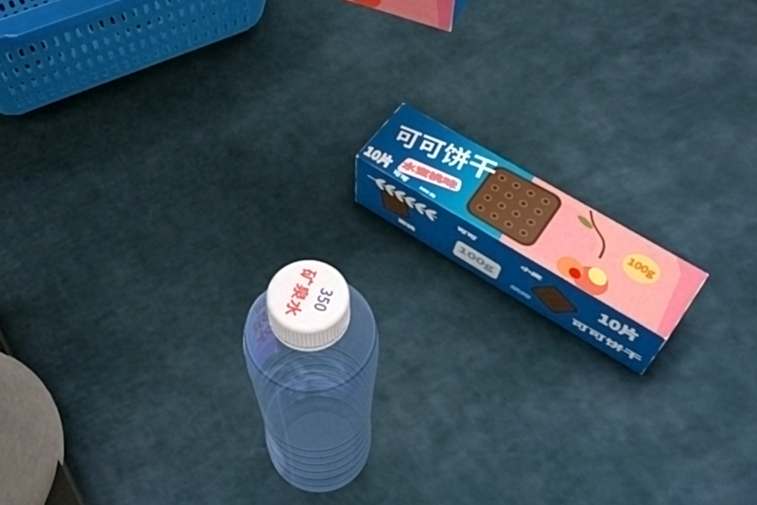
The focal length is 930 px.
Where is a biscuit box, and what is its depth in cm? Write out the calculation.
Pixel: (601, 263)
Opposite edges: (370, 139), (676, 325)
Size in the image = √((676 − 370)² + (325 − 139)²) = 358 px
Actual size ≈ 20.5 cm
Depth = focal length × actual size / size in the image = 930 × 20.5 / 358 = 53.3 cm
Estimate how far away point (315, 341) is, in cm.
36.1
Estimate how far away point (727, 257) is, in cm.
57.4
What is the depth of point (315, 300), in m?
0.360
